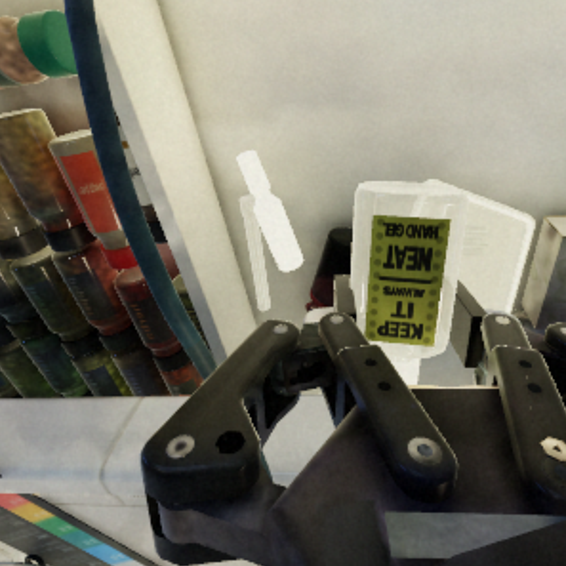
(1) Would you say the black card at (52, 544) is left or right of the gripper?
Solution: Left, no doubt.
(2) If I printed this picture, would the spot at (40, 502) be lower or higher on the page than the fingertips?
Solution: The spot at (40, 502) is lower in the picture.
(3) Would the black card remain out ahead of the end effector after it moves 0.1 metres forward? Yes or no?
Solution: no
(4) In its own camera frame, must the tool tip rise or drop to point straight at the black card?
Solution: It's down.
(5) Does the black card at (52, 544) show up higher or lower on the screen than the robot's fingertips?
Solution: In the image, the black card at (52, 544) appears lower than the robot's fingertips.
